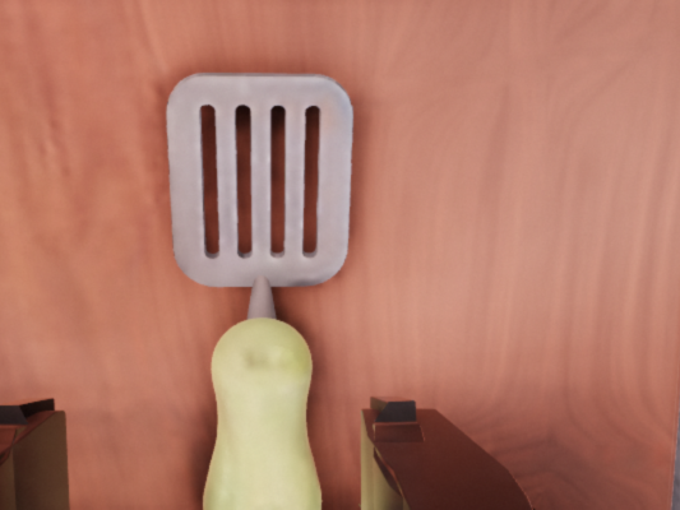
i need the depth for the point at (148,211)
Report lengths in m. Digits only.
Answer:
0.151
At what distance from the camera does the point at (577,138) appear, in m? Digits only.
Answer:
0.156
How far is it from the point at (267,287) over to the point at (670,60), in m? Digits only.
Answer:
0.087
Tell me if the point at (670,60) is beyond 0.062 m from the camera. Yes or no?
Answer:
Yes
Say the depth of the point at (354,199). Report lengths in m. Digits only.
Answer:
0.154
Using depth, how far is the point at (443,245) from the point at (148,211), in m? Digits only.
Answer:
0.057
